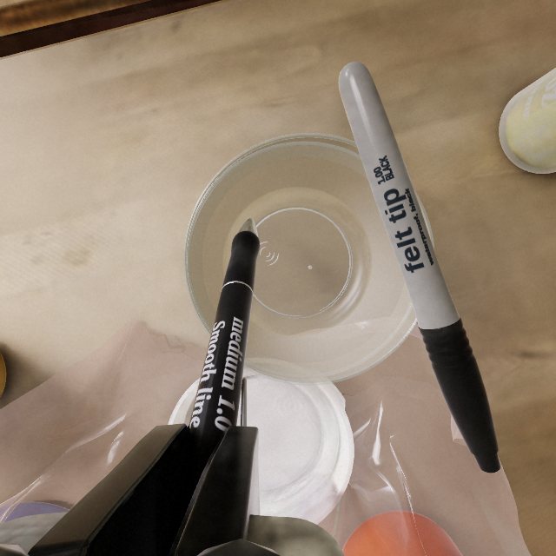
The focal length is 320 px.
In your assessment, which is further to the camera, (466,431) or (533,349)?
(533,349)

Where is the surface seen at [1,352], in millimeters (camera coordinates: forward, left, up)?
(179, 155, -42)

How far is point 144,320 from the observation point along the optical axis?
17.8 centimetres

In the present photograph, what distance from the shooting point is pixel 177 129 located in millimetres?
174

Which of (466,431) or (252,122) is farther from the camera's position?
(252,122)

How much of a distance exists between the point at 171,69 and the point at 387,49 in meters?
0.12

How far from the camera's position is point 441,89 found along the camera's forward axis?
17.4cm

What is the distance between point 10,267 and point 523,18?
31.2cm

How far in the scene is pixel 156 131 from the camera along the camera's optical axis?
0.17m

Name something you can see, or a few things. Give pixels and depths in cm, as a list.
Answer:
- grey marker (409,226): 9.6 cm

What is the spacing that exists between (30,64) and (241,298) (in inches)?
7.37

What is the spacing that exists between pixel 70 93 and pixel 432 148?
200mm

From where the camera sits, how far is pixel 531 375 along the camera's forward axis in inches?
7.12

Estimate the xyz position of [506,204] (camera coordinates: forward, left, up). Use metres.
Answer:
(0.177, -0.127, 0.041)

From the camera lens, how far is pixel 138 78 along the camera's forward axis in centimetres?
17.3

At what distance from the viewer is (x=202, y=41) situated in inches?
6.79

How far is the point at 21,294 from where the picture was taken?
177mm
